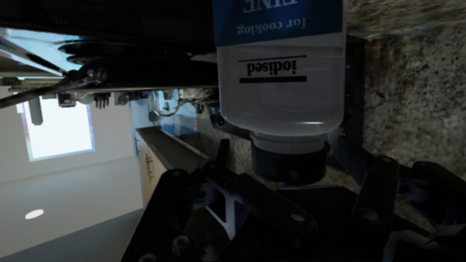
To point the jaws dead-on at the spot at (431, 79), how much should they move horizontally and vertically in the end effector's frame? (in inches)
To center the spot at (431, 79) on the tool axis, the gripper moves 14.2 inches to the right and 0.8 inches up.

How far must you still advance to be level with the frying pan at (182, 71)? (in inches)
The frying pan at (182, 71): 4.2 inches.

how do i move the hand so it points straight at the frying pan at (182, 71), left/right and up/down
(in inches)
Correction is 4.4 inches to the left and 2.0 inches up.

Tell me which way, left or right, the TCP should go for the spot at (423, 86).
Right, as far as I can tell.

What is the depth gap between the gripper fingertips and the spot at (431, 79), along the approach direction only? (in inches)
Something like 9.5 inches.

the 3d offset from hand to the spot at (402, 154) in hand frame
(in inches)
You'd move 13.5 inches to the right, 6.1 inches down and 9.6 inches forward.

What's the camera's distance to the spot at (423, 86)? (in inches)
Close to 16.3 inches.

